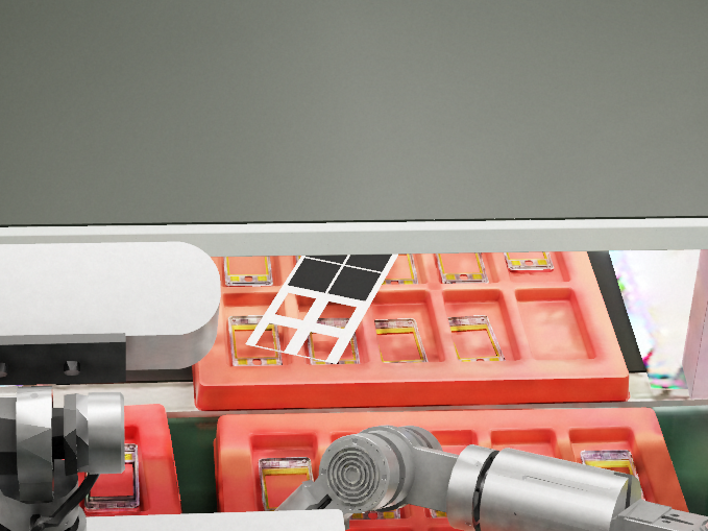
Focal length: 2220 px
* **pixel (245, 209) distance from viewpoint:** 1.51 m
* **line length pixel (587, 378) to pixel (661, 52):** 0.51 m
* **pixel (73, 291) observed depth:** 0.93 m
